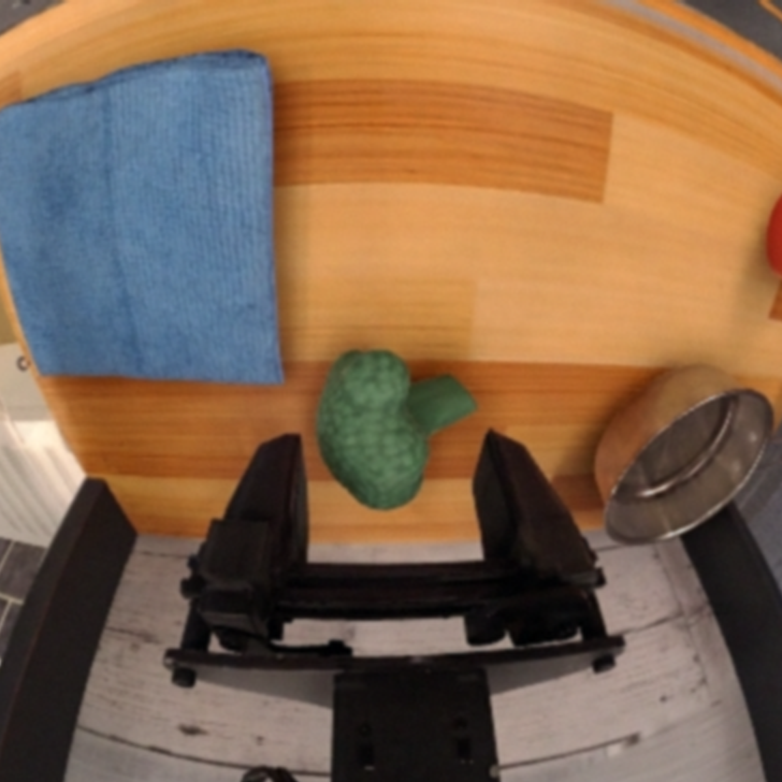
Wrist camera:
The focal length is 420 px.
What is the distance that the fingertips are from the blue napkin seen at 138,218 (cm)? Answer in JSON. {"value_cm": 10.5}
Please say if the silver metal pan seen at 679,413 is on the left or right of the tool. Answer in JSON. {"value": "right"}
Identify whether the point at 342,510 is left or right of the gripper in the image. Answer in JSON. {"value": "left"}
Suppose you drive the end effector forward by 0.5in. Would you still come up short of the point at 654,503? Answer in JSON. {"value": true}
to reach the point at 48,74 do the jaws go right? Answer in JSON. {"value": false}
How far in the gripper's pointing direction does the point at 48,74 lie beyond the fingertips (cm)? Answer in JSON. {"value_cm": 3.3}
